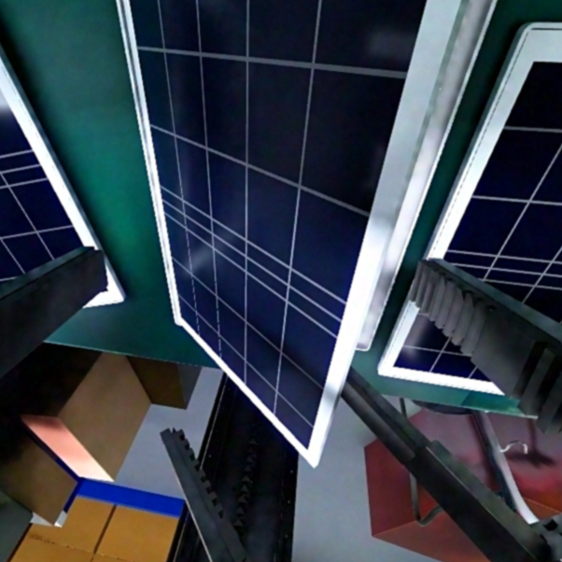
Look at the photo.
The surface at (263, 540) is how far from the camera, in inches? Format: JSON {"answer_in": 16.1}
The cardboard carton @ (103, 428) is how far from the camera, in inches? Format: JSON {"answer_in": 29.1}
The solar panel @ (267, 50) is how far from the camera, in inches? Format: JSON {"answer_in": 4.1}
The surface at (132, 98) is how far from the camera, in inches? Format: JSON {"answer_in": 7.3}
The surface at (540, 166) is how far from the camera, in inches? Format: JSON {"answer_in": 7.0}
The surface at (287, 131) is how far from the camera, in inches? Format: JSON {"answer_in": 4.3}
